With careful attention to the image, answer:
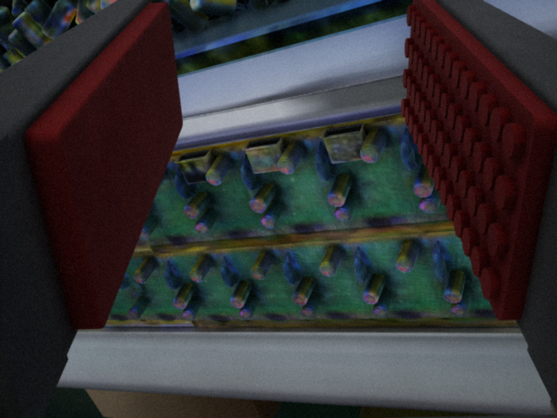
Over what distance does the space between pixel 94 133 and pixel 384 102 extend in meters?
0.14

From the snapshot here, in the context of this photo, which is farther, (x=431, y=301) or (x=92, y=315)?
(x=431, y=301)

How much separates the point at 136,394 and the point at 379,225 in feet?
4.32

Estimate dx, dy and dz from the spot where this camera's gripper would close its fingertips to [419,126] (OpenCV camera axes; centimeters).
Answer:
(2.0, 1.2, -1.0)

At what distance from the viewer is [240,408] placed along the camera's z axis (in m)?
1.30

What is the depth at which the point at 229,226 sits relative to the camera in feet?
0.83

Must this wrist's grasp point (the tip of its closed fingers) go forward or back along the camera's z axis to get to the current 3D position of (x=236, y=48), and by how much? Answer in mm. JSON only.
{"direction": "forward", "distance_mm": 43}

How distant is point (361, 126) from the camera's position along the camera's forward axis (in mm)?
205

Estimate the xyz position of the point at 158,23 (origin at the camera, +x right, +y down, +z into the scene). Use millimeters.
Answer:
(-18, -27, 92)

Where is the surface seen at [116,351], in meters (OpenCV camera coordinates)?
(-0.087, 0.077, 0.333)

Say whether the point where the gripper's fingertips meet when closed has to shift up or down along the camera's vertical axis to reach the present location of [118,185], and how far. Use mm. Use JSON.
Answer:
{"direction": "down", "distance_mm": 22}

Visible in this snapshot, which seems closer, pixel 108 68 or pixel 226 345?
pixel 108 68

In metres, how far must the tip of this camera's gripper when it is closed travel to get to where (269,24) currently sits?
0.04

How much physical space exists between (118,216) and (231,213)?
0.595ft

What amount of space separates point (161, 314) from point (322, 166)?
13.5cm

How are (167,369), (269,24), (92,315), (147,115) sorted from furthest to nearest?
(167,369), (269,24), (147,115), (92,315)

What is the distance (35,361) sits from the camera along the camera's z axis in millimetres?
53

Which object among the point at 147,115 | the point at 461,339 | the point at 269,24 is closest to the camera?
the point at 147,115

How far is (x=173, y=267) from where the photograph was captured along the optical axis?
28.2 cm

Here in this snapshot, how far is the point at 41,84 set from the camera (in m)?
0.06

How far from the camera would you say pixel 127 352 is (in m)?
0.33

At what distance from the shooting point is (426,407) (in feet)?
0.90

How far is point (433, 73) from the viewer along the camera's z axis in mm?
86

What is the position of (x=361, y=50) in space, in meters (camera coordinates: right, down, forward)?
(0.025, -0.047, 0.185)

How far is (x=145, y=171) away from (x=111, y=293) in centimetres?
2.1

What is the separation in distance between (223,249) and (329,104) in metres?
0.09

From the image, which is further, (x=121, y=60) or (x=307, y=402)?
(x=307, y=402)
